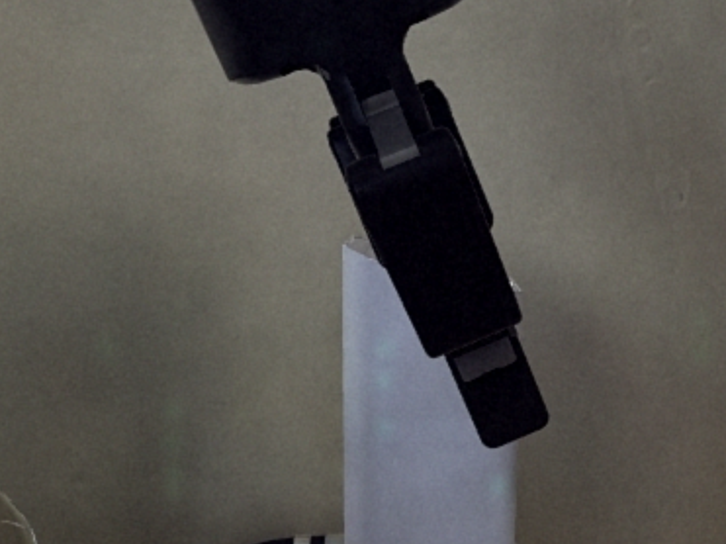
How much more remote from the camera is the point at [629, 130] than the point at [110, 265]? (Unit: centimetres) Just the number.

11.6

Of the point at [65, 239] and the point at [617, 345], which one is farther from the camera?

point at [617, 345]

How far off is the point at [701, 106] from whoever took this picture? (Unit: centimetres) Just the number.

73.4

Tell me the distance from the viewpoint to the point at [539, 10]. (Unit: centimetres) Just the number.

67.3

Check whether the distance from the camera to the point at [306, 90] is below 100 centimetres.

yes

